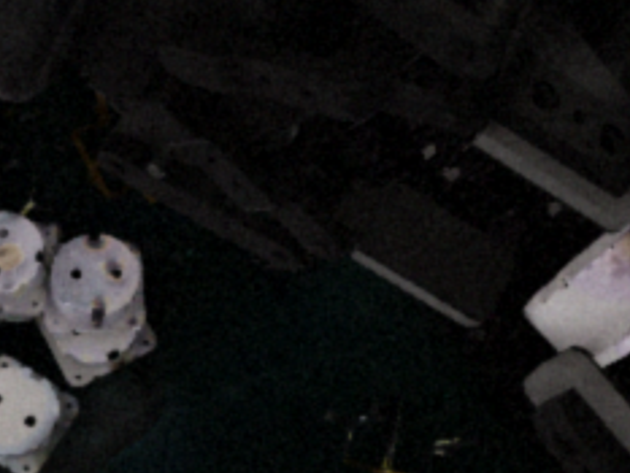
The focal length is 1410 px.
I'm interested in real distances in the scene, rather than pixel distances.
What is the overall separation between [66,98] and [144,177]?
0.384 m

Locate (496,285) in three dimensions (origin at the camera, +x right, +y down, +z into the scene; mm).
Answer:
(45, 12, 351)

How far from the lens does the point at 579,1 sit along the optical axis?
0.907 metres

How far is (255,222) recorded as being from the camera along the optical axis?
1.178 feet

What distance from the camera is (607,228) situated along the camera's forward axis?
289 millimetres

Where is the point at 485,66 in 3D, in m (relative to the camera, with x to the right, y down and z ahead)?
(0.032, -0.032, 0.261)

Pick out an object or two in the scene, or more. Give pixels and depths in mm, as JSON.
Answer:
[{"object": "white socket block", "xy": [625, 304], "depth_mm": 304}]

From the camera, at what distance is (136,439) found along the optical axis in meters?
0.681

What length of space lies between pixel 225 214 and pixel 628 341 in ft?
0.367

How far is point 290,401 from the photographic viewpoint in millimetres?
697

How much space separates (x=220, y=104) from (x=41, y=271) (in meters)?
0.366

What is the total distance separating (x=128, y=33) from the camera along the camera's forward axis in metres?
0.308

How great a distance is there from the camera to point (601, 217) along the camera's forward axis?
287 mm

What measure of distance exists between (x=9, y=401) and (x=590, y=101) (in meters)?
0.437

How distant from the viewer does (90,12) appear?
303mm
